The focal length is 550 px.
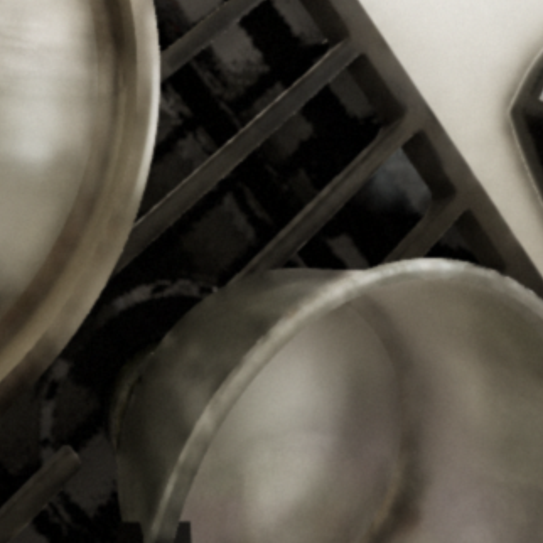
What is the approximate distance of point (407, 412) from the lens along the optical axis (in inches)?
10.10

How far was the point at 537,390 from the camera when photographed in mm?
210

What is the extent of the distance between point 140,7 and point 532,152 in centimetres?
31.1

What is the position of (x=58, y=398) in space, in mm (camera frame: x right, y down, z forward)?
(-111, 63, 285)

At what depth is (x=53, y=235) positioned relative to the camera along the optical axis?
4.94 inches

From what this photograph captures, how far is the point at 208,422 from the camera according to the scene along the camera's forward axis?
13.0 centimetres

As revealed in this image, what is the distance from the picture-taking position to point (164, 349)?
18.6cm

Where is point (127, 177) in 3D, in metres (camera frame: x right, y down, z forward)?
(-0.034, -0.022, 0.123)

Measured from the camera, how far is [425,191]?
35.3 centimetres

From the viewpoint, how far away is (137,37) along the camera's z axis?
11.9 centimetres

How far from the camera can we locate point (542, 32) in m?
0.381

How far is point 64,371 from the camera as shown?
0.285 meters

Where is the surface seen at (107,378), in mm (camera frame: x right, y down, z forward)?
(-89, 54, 296)
